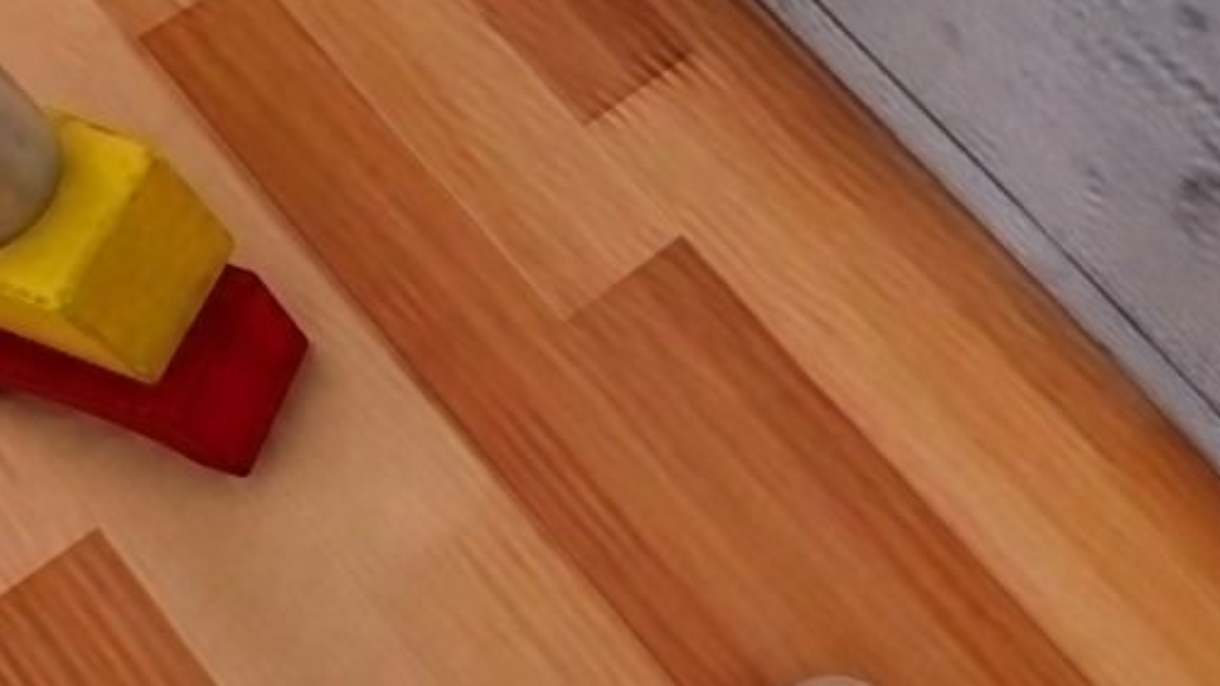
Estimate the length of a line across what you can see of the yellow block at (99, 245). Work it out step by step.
Real span ≈ 3.0 cm
Edge pixels: (36, 221), (212, 288)
Span in pixels = √((212 − 36)² + (288 − 221)²) = 188 px
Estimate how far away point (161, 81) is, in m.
0.23
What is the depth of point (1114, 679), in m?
0.21
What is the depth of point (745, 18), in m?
0.25
